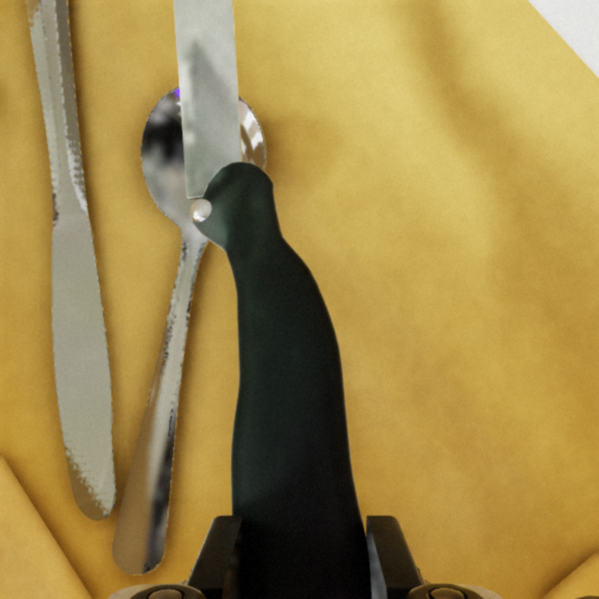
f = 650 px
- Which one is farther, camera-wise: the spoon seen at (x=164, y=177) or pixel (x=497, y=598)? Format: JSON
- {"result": "spoon seen at (x=164, y=177)"}
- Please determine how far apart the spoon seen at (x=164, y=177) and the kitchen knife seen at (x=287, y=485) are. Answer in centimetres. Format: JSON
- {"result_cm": 12.7}
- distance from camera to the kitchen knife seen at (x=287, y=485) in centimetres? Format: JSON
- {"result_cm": 13.0}
